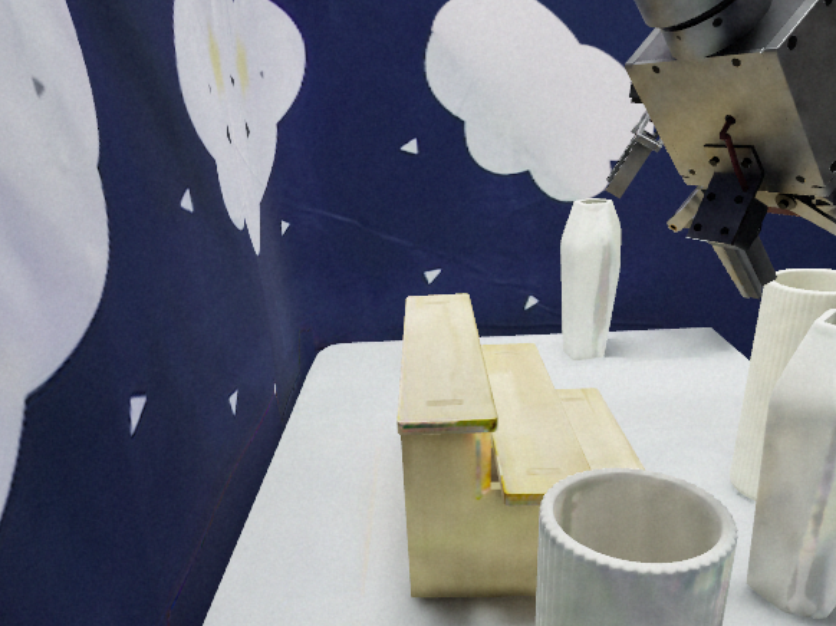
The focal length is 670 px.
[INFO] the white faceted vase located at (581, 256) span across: 7.4 centimetres
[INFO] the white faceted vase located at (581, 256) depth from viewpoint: 89.8 centimetres
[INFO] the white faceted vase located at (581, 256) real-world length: 22.2 centimetres
